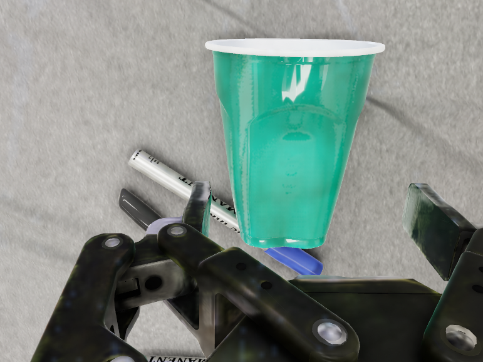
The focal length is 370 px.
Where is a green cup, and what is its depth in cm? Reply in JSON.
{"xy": [279, 203], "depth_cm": 21.7}
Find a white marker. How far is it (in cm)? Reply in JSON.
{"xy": [138, 212], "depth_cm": 26.8}
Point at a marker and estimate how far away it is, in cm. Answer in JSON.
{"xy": [162, 178], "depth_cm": 26.3}
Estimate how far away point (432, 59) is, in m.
0.254
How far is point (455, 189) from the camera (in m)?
0.276
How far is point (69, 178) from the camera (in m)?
0.279
